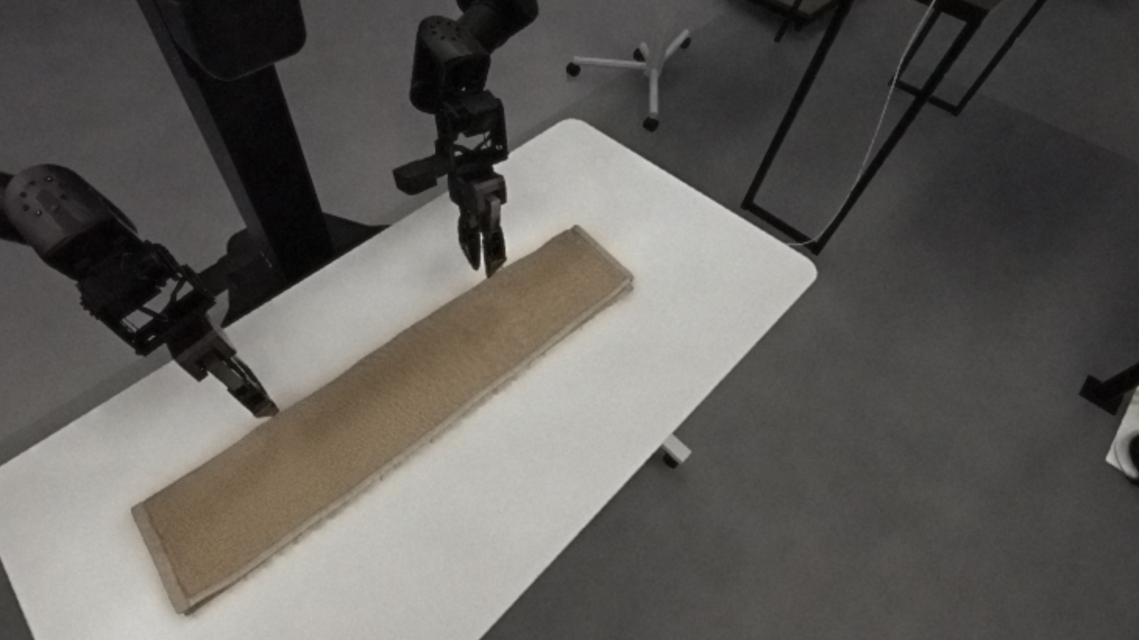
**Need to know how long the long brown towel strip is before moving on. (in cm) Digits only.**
79.1

